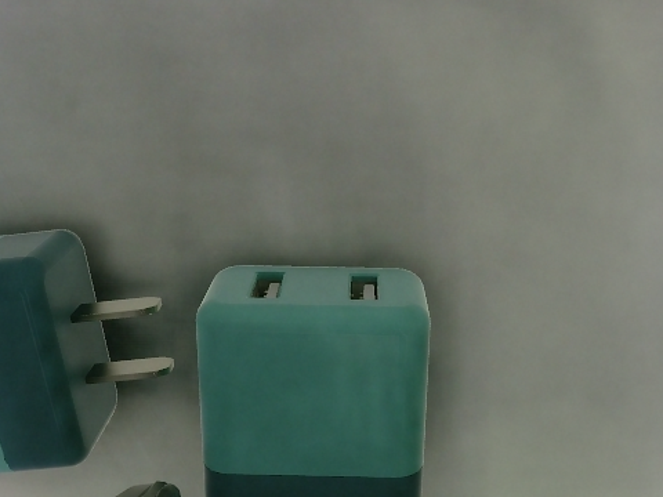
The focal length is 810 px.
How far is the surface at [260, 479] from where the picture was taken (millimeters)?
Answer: About 147 millimeters.
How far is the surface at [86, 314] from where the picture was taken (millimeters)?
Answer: About 149 millimeters.
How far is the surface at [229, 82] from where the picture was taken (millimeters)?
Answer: About 152 millimeters.
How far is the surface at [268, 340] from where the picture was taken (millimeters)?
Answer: About 138 millimeters.
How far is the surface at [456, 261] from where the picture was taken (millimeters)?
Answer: About 161 millimeters.
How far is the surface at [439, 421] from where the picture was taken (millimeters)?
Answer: About 172 millimeters.
